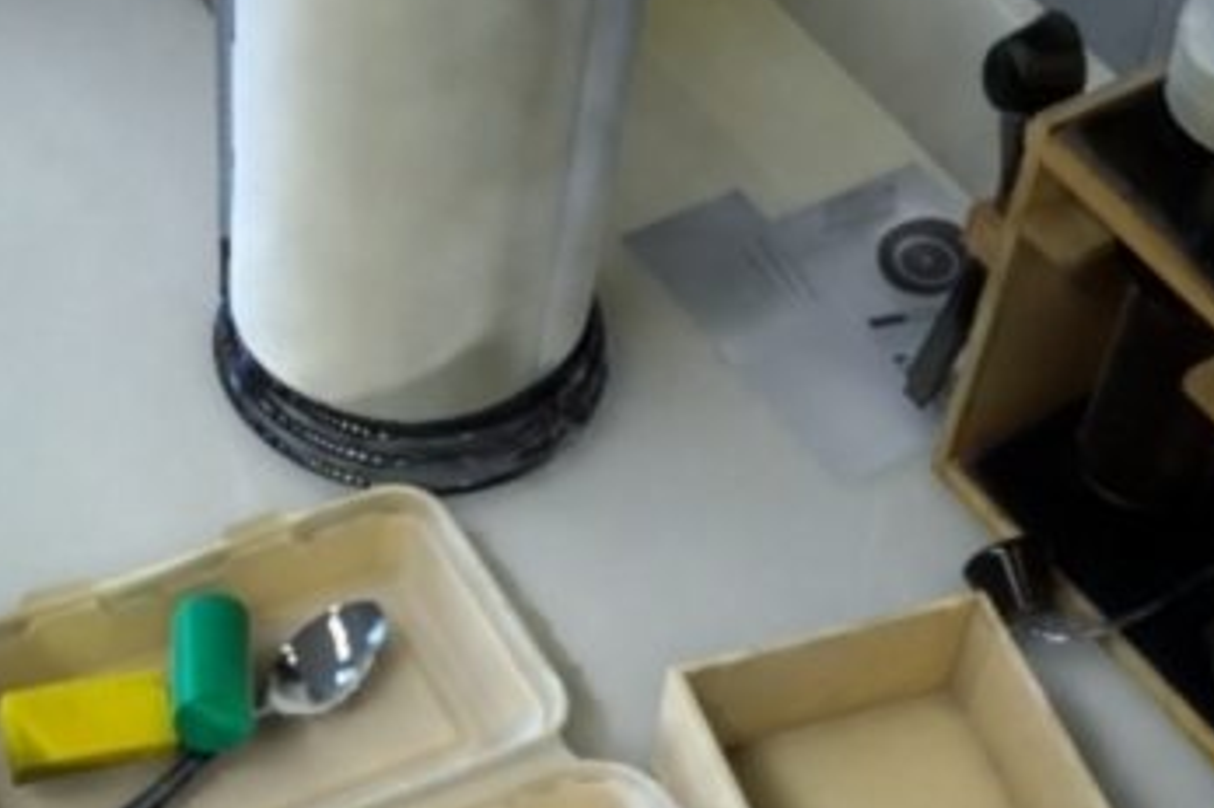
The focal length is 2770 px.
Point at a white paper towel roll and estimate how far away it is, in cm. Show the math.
Pixel: (404, 176)
Endpoints: (234, 40), (635, 44)
Apparent span = sqrt((635 - 234)^2 + (44 - 40)^2) = 401 px
True span: about 14.6 cm
Distance = focal length * true span / apparent span = 2770 * 14.6 / 401 = 100.9 cm
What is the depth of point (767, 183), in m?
1.275
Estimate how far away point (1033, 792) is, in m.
1.053
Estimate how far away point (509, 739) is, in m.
1.058
